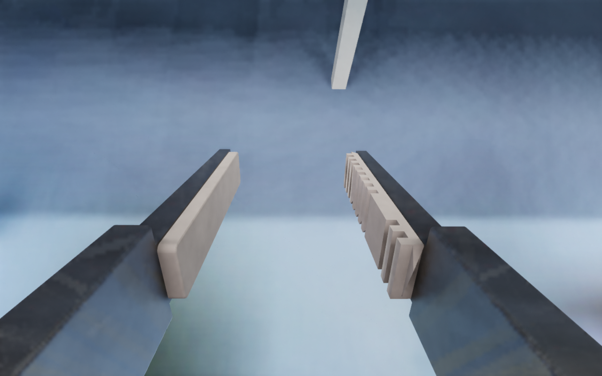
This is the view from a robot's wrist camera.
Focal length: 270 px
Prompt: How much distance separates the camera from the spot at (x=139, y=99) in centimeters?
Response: 74.2 centimeters

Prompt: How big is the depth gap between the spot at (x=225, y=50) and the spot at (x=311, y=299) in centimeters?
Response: 23.8 centimeters

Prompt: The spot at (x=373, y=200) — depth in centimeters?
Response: 6.1 centimeters

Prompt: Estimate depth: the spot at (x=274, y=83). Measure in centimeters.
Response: 77.2 centimeters

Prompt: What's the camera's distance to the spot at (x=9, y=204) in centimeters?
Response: 63.2 centimeters

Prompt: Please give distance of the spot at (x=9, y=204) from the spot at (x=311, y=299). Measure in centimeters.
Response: 72.6 centimeters

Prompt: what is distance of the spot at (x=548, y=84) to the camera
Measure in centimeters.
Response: 79.2 centimeters

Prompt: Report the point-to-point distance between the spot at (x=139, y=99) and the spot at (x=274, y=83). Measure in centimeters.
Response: 36.8 centimeters

